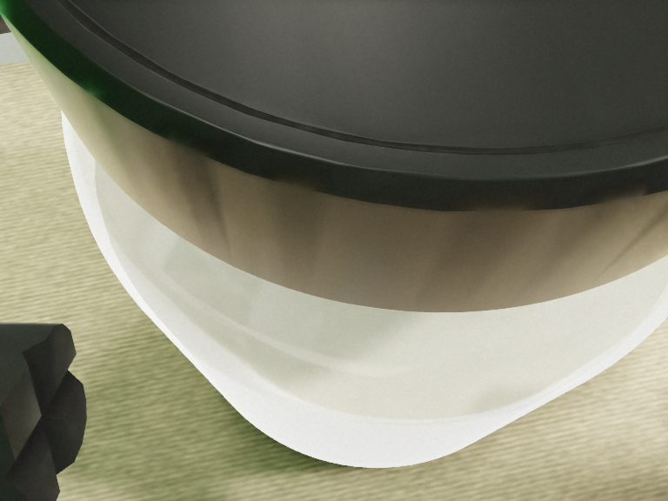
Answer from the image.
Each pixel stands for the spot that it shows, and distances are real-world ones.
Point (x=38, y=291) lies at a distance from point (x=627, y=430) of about 187 mm.
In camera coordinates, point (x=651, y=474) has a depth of 195 mm.
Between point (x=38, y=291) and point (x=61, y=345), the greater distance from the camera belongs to point (x=38, y=291).
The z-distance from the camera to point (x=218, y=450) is 198 mm.
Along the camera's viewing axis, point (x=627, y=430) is 200 mm out.
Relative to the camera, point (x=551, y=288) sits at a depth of 67 mm.
